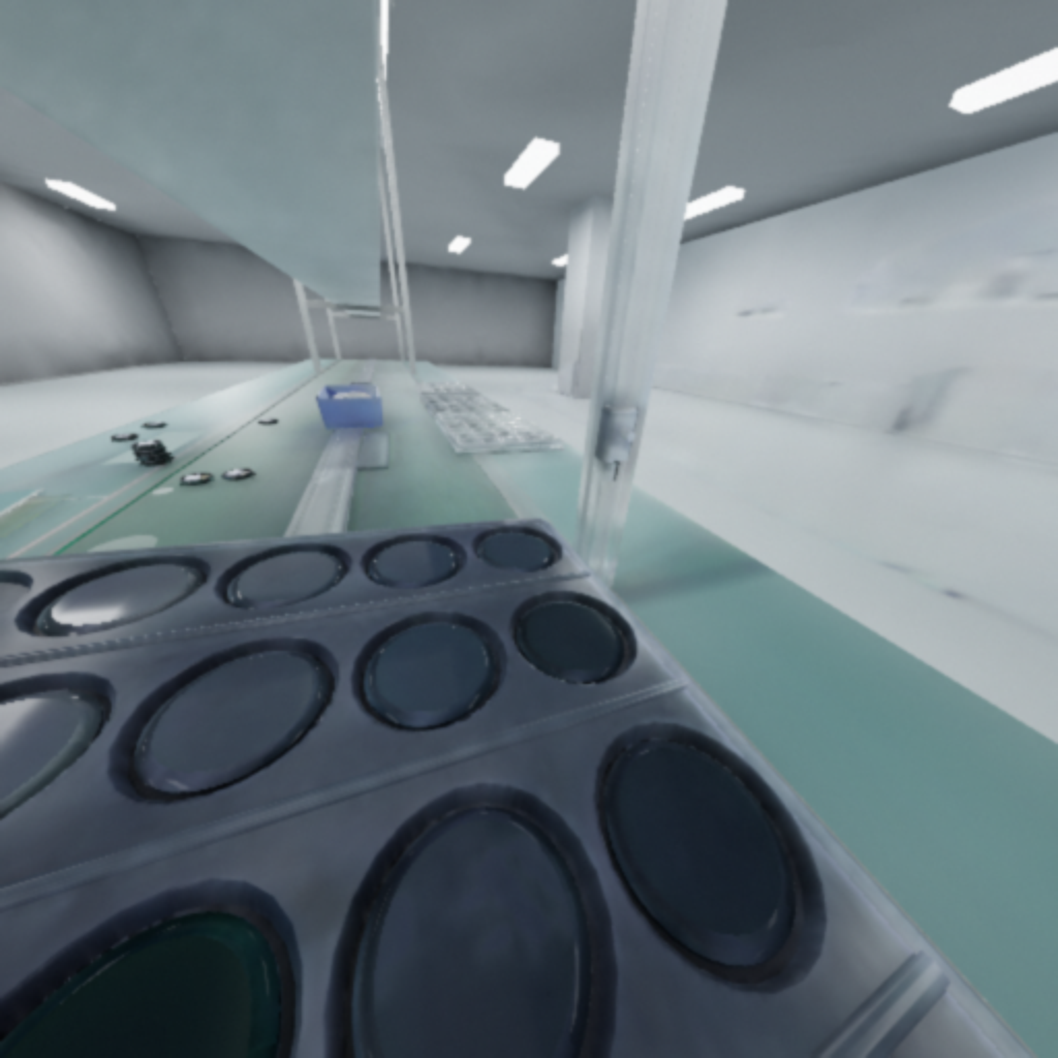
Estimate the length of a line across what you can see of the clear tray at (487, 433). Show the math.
True size ≈ 27.6 cm
Endpoints: (444, 435), (547, 431)
Size in pixels = √((547 − 444)² + (435 − 431)²) = 103 px
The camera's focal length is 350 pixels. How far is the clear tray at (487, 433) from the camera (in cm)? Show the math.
Distance = focal length × true size / size in pixels = 350 × 27.6 / 103 = 93.8 cm
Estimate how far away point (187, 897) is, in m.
0.068
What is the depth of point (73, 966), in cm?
6.1
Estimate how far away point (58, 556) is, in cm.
15.0
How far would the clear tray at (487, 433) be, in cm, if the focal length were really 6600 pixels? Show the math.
Distance = focal length × true size / size in pixels = 6600 × 27.6 / 103 = 1768.5 cm
